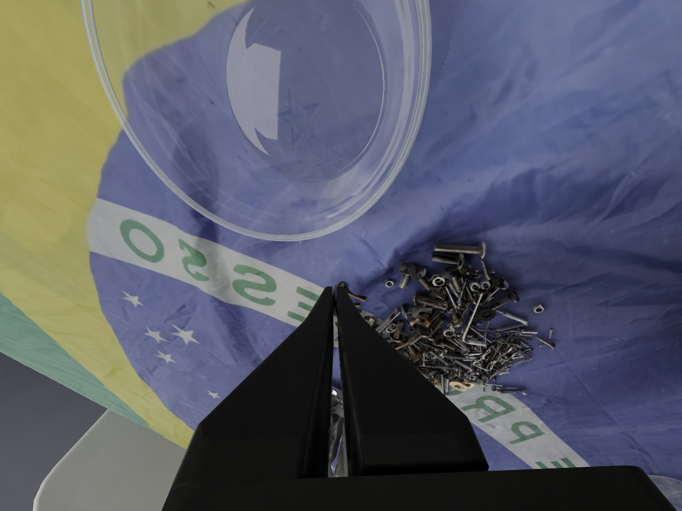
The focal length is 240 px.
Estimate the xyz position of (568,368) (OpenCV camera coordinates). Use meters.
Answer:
(0.206, 0.102, 0.218)

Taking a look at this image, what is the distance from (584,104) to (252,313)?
0.929ft

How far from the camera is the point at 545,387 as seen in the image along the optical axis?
9.33 inches

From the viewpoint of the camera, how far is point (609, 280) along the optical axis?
0.17 m

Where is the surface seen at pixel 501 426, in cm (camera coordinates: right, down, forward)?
(18.8, 20.1, 28.4)

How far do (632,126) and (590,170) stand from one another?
0.02 meters

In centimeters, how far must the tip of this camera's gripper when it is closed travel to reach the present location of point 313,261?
9.0

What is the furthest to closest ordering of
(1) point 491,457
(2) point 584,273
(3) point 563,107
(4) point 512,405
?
(1) point 491,457 → (4) point 512,405 → (2) point 584,273 → (3) point 563,107

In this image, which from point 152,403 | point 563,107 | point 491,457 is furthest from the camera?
point 152,403

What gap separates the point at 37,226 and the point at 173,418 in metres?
0.38

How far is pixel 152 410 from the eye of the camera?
0.43 metres

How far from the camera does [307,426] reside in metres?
0.04

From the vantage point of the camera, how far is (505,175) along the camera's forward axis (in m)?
0.14

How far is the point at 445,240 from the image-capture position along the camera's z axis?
17.2 cm

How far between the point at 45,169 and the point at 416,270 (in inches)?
12.12

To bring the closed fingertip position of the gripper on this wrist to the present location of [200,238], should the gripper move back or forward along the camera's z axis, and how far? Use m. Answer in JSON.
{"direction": "forward", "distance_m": 0.090}

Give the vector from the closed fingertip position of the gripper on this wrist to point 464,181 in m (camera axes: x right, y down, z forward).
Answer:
(0.080, -0.065, 0.035)

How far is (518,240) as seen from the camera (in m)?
0.16

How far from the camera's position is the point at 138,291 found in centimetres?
25.9

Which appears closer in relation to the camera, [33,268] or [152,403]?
[33,268]

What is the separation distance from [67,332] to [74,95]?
0.34 m

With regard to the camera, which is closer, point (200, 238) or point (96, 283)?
point (200, 238)

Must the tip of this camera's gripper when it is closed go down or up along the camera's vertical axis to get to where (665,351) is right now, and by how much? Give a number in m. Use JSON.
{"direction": "down", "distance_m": 0.057}

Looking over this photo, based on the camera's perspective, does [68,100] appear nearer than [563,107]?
No

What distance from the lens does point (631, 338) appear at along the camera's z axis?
191 millimetres

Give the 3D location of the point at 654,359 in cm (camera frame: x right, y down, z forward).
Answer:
(25.7, 8.5, 19.8)

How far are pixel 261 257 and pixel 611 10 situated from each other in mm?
239
